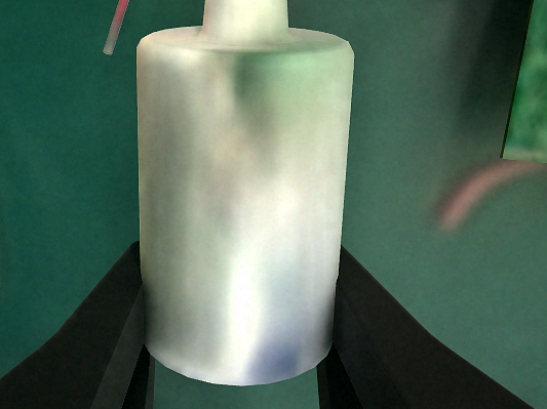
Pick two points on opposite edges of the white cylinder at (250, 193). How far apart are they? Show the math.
True span: about 2.5 cm
Edges: (138, 193), (344, 193)
Span in pixels = 344 - 138 = 206 px
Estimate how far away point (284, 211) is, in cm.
8.1
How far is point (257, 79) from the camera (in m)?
0.07
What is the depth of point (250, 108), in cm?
7.6
